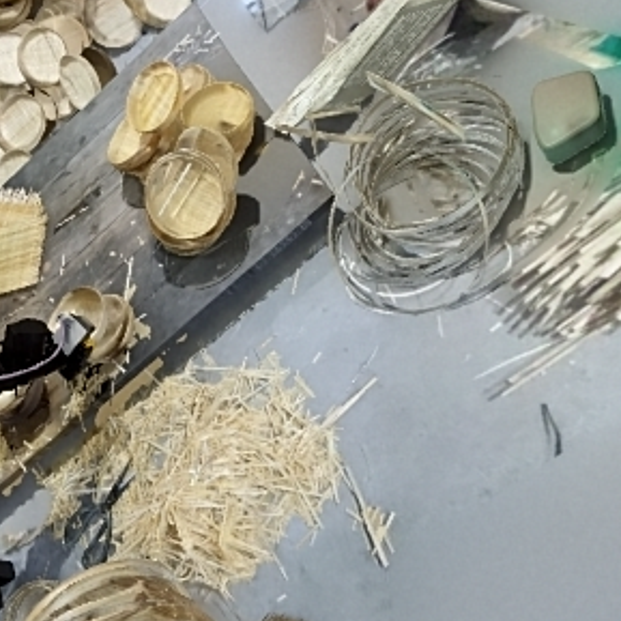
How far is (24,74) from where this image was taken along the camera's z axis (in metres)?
2.39

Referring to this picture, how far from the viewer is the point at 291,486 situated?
157.9cm

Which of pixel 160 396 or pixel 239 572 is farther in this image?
pixel 160 396

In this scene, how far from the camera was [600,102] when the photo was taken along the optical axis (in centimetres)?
148.4

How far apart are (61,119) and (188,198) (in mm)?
846

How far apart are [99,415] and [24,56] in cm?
112.5

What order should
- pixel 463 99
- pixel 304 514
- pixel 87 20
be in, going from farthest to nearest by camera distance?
pixel 87 20, pixel 463 99, pixel 304 514

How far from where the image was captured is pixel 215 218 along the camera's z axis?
1.69 metres

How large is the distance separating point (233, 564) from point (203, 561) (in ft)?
0.22

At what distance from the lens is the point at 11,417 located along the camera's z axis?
1.84m

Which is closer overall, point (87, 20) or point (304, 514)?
point (304, 514)

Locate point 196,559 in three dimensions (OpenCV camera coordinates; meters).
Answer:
(-0.224, 0.492, 1.608)

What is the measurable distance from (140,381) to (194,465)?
0.29 metres

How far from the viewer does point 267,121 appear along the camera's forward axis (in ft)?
6.00

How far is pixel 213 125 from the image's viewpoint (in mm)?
1826

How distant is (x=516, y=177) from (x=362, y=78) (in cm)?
44.3

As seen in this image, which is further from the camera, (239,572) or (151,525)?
(151,525)

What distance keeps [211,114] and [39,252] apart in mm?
604

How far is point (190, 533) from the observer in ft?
5.33

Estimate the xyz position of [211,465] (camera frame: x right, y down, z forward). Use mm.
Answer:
(-200, 314, 1658)

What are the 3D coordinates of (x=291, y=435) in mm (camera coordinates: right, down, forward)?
(-38, 247, 1616)

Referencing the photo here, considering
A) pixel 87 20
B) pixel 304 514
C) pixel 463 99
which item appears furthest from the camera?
pixel 87 20

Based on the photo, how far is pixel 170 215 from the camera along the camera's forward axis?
1.73 metres
